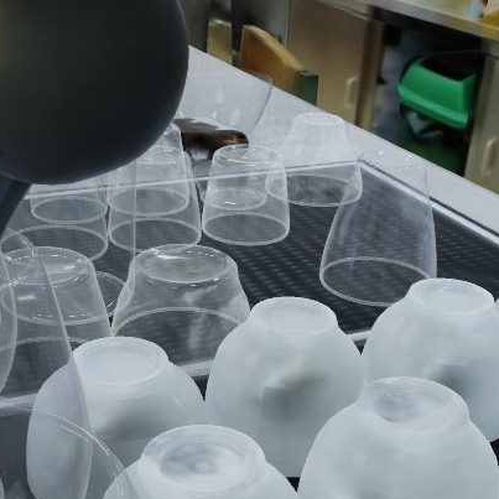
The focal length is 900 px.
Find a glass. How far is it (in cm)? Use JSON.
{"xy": [388, 191], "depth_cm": 51.6}
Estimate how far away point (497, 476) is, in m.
0.32
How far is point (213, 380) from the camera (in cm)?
39.2
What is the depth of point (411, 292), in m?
0.41
